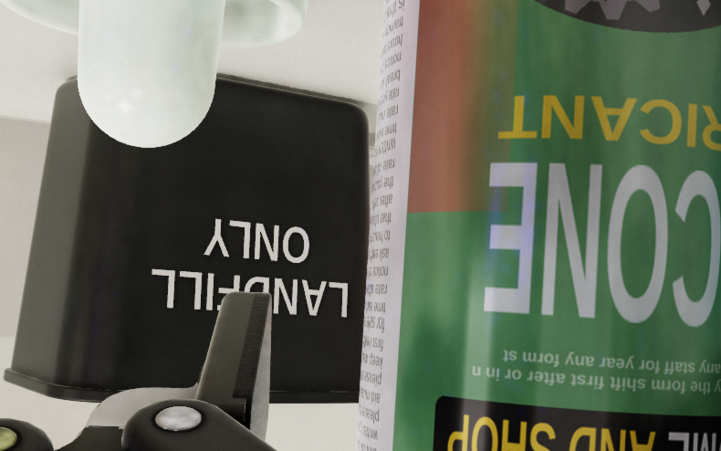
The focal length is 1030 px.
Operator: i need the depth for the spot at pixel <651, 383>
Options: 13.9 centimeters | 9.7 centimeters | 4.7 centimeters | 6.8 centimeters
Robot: 13.9 centimeters
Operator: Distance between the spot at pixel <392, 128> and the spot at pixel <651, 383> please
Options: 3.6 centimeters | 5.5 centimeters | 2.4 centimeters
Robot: 5.5 centimeters
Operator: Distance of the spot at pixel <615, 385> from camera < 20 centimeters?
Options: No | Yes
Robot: Yes
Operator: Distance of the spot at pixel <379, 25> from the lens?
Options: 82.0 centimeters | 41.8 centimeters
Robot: 41.8 centimeters
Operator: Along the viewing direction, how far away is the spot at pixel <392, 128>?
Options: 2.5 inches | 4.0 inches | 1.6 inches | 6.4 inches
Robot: 6.4 inches
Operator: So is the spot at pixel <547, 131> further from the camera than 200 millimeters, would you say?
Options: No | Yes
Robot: No
